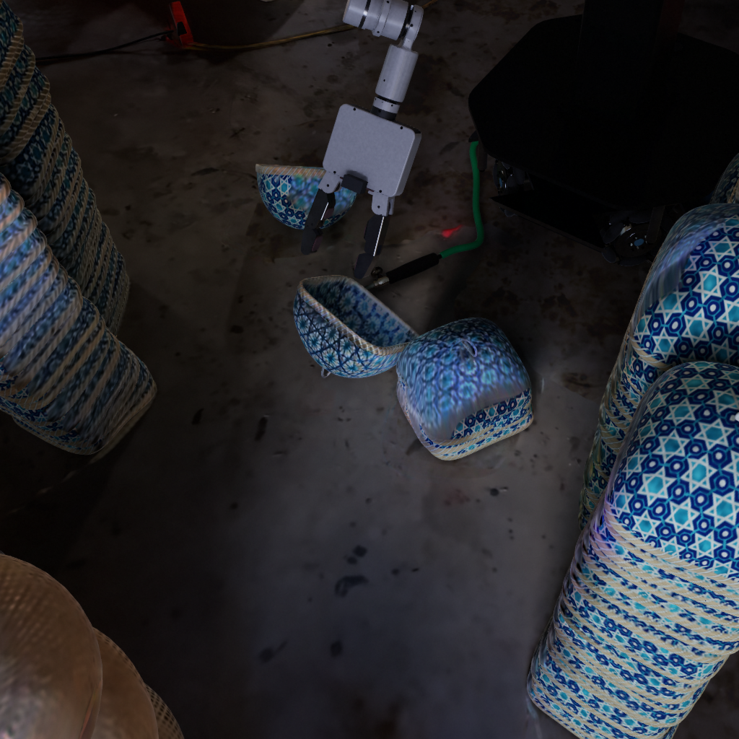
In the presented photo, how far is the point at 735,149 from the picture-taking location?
183.3 centimetres

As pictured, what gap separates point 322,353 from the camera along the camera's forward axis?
177.2 centimetres

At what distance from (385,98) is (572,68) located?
490 mm

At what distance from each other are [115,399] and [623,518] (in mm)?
1034

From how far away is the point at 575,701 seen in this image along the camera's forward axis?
139.6 cm

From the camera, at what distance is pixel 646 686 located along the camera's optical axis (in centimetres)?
124.8

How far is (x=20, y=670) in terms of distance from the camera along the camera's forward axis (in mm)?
1003

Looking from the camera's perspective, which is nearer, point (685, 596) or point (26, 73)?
point (685, 596)

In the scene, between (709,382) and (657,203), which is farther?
(657,203)

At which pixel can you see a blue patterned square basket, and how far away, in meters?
(340,306), 1.942 meters

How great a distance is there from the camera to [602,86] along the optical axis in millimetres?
1840

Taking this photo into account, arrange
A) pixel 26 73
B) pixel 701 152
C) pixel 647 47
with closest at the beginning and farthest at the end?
1. pixel 26 73
2. pixel 647 47
3. pixel 701 152

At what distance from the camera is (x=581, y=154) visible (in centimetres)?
184.9

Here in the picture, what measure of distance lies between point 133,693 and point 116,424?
678mm

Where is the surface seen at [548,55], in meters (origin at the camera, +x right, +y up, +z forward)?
(0.373, 0.653, 2.026)

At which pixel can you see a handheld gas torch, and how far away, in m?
(405, 272), 2.007 m

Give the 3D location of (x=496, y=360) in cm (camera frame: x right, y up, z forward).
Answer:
(22.1, 1.6, 169.5)

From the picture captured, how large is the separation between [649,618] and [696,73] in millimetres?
1260

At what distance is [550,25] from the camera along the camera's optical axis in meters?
2.083
